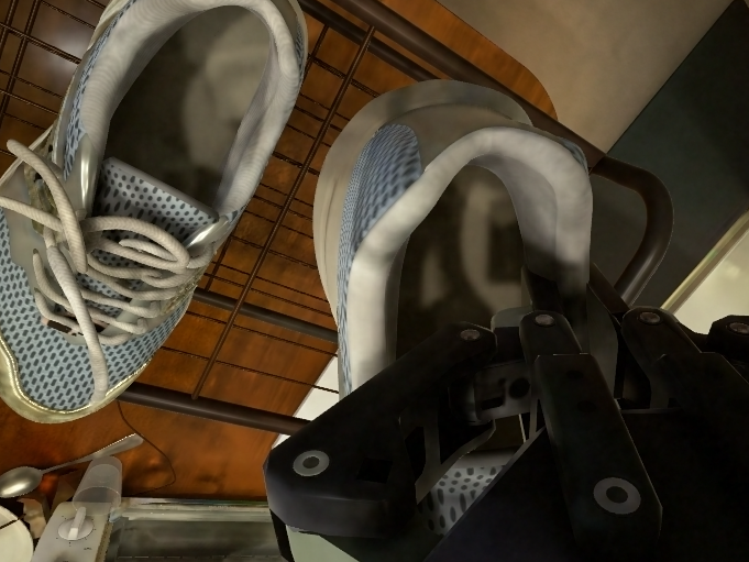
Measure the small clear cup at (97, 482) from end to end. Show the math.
True span ≈ 7.1 cm
Endpoints: (97, 458), (97, 515)
Apparent span = 515 - 458 = 57 px
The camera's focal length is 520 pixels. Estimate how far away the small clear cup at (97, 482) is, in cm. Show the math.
Distance from the camera = focal length × true span / apparent span = 520 × 7.1 / 57 = 64.8 cm
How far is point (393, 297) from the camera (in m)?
0.146
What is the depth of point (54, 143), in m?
0.208
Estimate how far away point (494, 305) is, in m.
0.202
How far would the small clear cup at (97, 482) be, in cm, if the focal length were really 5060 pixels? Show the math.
Distance from the camera = focal length × true span / apparent span = 5060 × 7.1 / 57 = 630.3 cm
